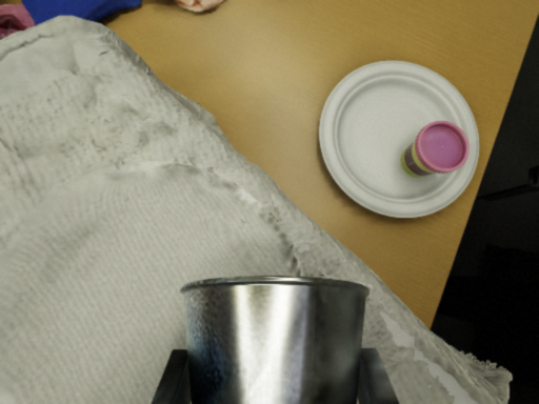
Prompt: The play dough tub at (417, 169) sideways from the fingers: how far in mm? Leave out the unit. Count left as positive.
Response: -149

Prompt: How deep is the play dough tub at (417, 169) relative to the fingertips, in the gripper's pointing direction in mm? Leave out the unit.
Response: 238

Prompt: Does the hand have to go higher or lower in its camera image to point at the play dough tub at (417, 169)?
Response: up

